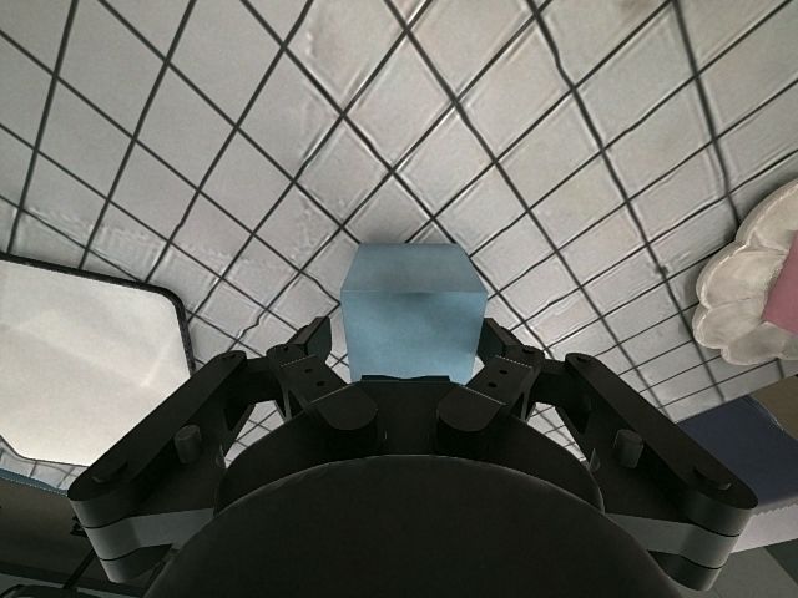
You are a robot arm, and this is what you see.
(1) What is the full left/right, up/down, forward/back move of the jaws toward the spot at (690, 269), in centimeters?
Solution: Head 20.7 centimetres right, 2.9 centimetres up and 4.1 centimetres forward.
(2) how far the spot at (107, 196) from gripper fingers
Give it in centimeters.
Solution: The gap is 20.6 centimetres.
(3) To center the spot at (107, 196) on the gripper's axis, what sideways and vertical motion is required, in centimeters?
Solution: To line the gripper up with the spot at (107, 196) in its own frame, it should move 18.8 centimetres left and 7.8 centimetres up.
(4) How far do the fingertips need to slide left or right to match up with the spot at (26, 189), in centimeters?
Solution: Should be 23.8 centimetres left.
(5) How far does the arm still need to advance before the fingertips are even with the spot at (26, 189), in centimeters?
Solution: Around 2.8 centimetres forward.
